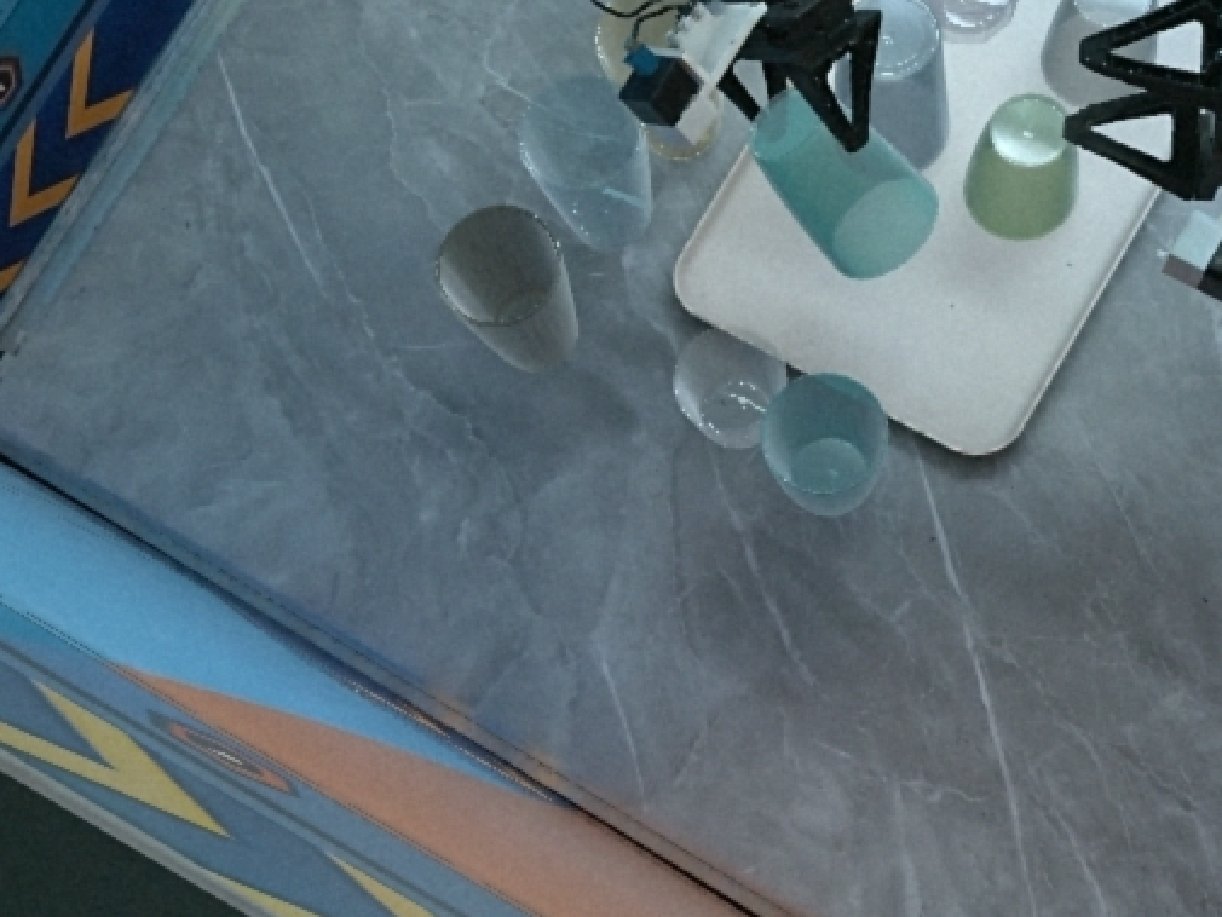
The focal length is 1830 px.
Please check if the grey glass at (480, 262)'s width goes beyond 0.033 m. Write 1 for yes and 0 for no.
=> 1
